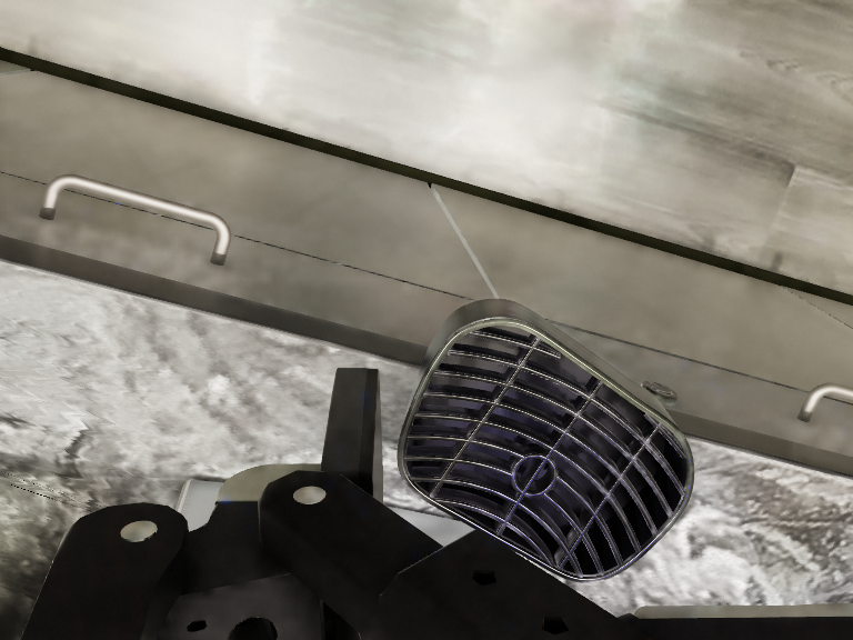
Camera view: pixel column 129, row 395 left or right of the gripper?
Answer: left
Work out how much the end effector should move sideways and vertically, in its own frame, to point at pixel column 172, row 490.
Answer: left by 16.0 cm, down by 17.6 cm
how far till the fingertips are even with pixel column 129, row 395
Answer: 26.8 cm
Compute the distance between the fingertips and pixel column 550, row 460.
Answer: 28.2 cm
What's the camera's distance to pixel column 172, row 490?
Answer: 48.4 cm
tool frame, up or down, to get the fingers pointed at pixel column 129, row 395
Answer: down
